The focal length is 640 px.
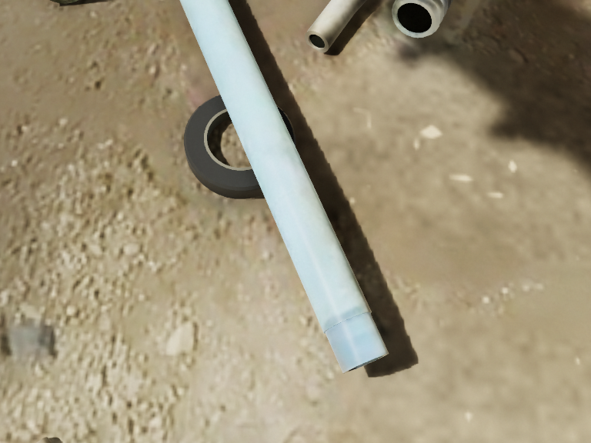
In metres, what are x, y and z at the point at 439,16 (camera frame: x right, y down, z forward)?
(0.099, -0.141, 0.443)

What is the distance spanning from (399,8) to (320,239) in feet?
0.641

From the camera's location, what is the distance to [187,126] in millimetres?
402

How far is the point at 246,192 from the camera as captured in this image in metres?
0.396

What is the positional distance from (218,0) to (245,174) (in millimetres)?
113

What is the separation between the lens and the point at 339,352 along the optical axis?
343mm

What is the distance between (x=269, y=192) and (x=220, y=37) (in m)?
0.105

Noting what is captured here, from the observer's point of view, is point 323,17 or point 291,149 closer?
point 291,149

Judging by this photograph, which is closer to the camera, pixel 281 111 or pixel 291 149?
pixel 291 149

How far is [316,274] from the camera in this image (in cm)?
35.0

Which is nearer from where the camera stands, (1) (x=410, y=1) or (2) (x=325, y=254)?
(2) (x=325, y=254)

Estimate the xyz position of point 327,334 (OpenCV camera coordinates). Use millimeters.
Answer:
(17, 62, 350)

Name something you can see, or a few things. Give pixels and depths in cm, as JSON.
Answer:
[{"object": "plastic pipe", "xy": [354, 323], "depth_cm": 34.1}, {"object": "dark tape roll", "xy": [206, 114], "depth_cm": 40.7}]

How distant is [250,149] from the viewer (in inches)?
14.91

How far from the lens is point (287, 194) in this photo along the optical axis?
36.4 cm

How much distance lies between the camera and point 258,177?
378mm

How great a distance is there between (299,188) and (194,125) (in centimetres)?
8.7

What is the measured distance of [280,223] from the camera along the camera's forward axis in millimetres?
366
